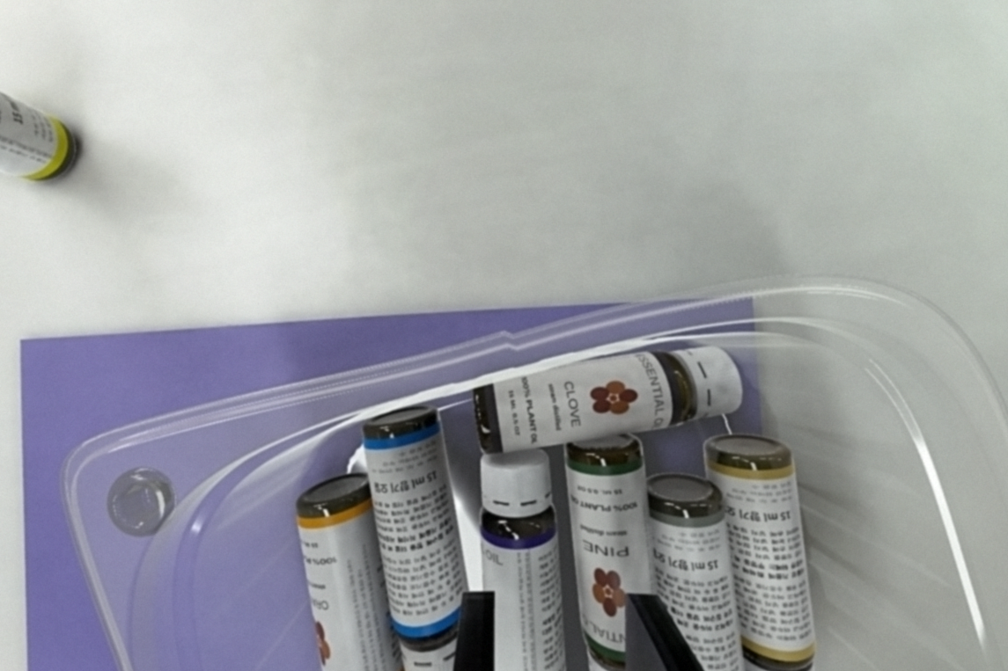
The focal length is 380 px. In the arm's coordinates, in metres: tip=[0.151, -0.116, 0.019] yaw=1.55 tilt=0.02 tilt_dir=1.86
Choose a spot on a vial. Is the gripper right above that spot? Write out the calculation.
Vial: pixel (421, 573)
Spot straight below the gripper: (545, 573)
Error right in the picture ≈ -0.035 m
Error up in the picture ≈ 0.001 m
Picture right, in the arm's axes = (cos(yaw), sin(yaw)) = (cos(1.55), sin(1.55)) = (0.021, 1.000)
Picture up, in the arm's axes = (-sin(yaw), cos(yaw)) = (-1.000, 0.021)
Move = error right * picture right + error up * picture up = -0.035 * (0.021, 1.000) + 0.001 * (-1.000, 0.021) = (-0.002, -0.035) m
Goal = tip + move = (0.151, -0.116) + (-0.002, -0.035) = (0.149, -0.151) m
Distance to move = sqrt((-0.002)^2 + (-0.035)^2) = 0.035 m
Lined up (within 0.02 m)? 0.035 >= 0.02, so no
